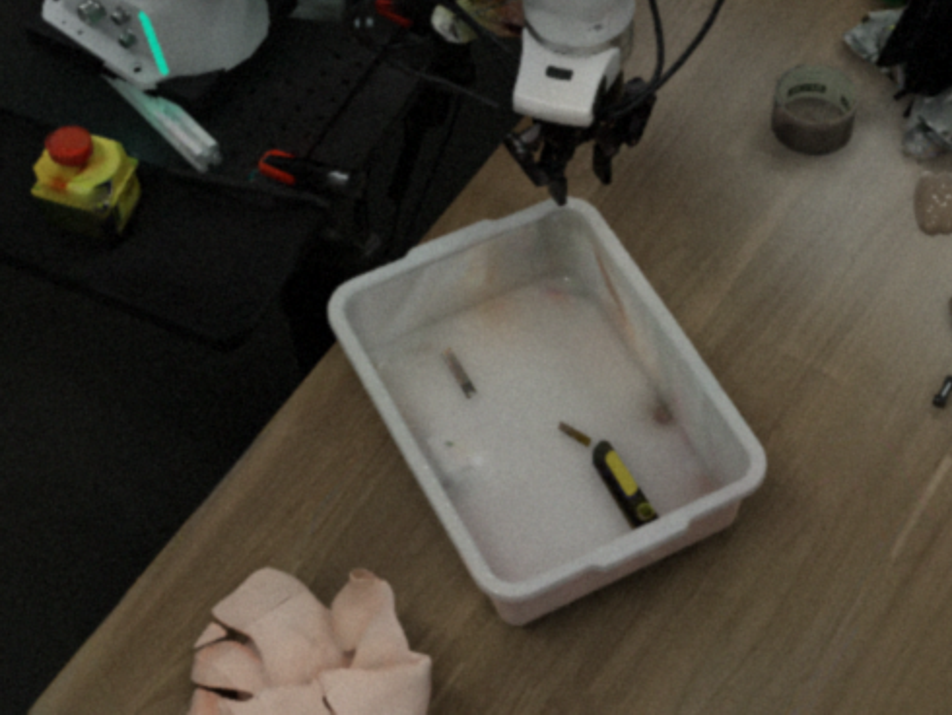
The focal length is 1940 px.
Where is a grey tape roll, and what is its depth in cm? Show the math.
Location: (807, 142)
Edges: (809, 154), (819, 64)
Size in the image = √((819 − 809)² + (154 − 64)²) = 91 px
Actual size ≈ 9.6 cm
Depth = focal length × actual size ÷ size in the image = 1940 × 9.6 ÷ 91 = 204.7 cm
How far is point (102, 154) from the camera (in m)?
1.779
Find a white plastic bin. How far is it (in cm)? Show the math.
Location: (482, 461)
Edges: (412, 474), (677, 324)
Size in the image = √((677 − 412)² + (474 − 324)²) = 305 px
Actual size ≈ 27.0 cm
Depth = focal length × actual size ÷ size in the image = 1940 × 27.0 ÷ 305 = 171.7 cm
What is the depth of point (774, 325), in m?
1.823
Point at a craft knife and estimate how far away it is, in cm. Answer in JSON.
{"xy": [601, 461], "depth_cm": 171.2}
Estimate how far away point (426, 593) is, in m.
1.652
